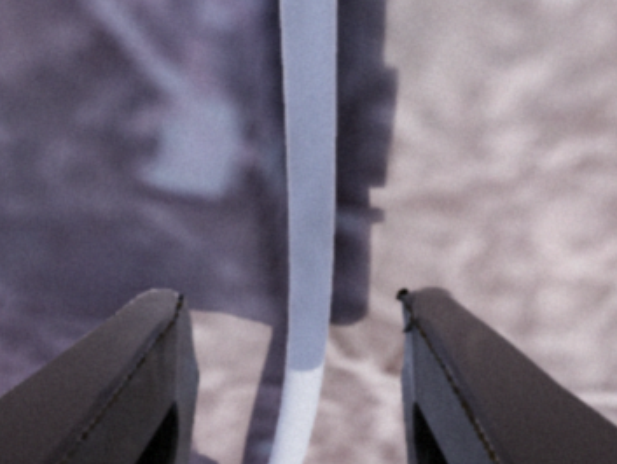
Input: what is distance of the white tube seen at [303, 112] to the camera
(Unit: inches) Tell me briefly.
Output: Estimated at 3 inches.
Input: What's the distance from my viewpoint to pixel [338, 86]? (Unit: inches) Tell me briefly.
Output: The camera is 4 inches from pixel [338, 86].
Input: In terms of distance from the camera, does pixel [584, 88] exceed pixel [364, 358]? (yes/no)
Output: no
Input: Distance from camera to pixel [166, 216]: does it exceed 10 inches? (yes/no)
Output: no
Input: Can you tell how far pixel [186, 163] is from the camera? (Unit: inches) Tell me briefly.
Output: 4 inches from the camera.
